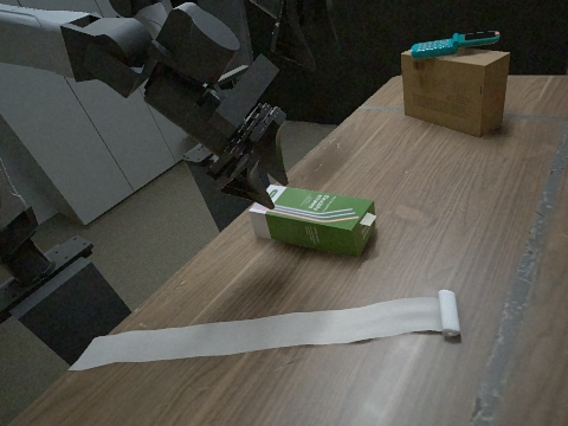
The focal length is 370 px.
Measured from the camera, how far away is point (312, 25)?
68.4cm

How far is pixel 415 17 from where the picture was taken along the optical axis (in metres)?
2.00

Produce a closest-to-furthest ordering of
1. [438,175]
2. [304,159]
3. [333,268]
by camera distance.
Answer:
1. [333,268]
2. [438,175]
3. [304,159]

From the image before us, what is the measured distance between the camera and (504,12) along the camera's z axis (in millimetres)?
1749

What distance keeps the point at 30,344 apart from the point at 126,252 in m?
0.63

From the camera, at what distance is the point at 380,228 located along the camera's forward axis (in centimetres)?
56.8

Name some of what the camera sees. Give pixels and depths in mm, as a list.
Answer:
- teal flip phone (424, 53): 696 mm
- brown cardboard box (440, 95): 727 mm
- green package (340, 228): 508 mm
- white strip (227, 339): 479 mm

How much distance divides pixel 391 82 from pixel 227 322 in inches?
32.74

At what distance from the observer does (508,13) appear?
1741 millimetres

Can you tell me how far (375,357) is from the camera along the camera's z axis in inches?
16.02

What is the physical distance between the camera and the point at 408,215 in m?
0.57

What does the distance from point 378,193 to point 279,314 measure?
0.28 m

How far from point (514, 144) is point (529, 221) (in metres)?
0.21

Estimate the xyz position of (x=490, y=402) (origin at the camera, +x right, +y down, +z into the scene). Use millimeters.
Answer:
(198, 182, 342)

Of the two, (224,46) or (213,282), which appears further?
(213,282)

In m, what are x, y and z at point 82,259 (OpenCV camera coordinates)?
(-0.384, 0.089, 0.716)

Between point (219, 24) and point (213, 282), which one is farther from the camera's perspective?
point (213, 282)

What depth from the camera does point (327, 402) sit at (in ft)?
1.26
